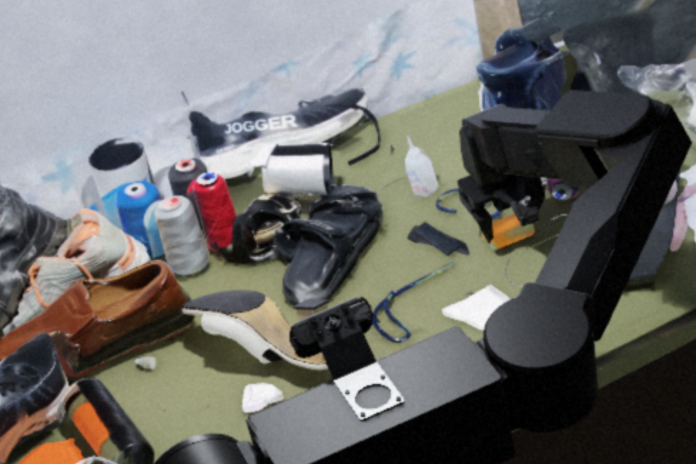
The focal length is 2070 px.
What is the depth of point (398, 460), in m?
2.210
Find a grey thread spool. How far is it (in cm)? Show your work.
Position in the image: (174, 233)
Edge pixels: (168, 198), (193, 273)
Size in pixels = √((193 - 168)² + (273 - 198)²) = 79 px
Physical size ≈ 11.6 cm
Distance = focal length × physical size / size in pixels = 2070 × 11.6 / 79 = 303.9 cm
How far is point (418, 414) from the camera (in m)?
2.189
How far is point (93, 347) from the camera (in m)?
2.809
